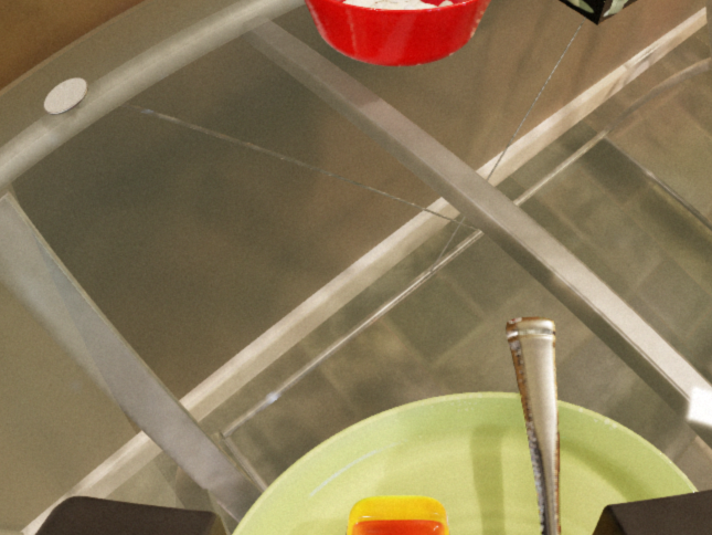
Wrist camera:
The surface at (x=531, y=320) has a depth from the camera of 18 centimeters.
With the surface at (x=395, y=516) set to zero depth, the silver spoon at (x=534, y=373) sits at 3 centimeters.
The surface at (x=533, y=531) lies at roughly 16 centimeters from the camera.
